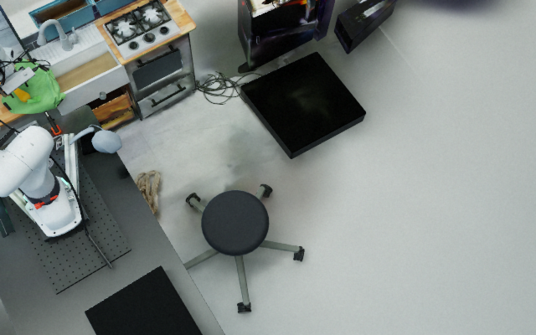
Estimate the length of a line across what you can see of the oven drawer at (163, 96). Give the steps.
Real size ~ 33.4 cm
Opposite edges: (139, 109), (194, 81)
Size in pixels = sqrt((194 - 139)**2 + (109 - 81)**2) = 62 px
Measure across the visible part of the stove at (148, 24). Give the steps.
Real size ~ 29.5 cm
Opposite edges: (113, 42), (169, 14)
Size in pixels = sqrt((169 - 113)**2 + (42 - 14)**2) = 63 px
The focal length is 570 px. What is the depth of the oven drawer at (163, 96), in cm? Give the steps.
Depth = focal length * real size / size in pixels = 570 * 33.4 / 62 = 307.1 cm
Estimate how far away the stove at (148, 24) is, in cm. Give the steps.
Depth = focal length * real size / size in pixels = 570 * 29.5 / 63 = 266.9 cm
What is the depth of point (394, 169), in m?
3.063
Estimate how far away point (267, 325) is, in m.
2.717
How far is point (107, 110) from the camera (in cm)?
281.9
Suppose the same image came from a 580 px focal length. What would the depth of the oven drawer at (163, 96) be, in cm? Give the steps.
Depth = focal length * real size / size in pixels = 580 * 33.4 / 62 = 312.5 cm
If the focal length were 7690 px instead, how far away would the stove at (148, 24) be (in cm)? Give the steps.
Depth = focal length * real size / size in pixels = 7690 * 29.5 / 63 = 3600.9 cm
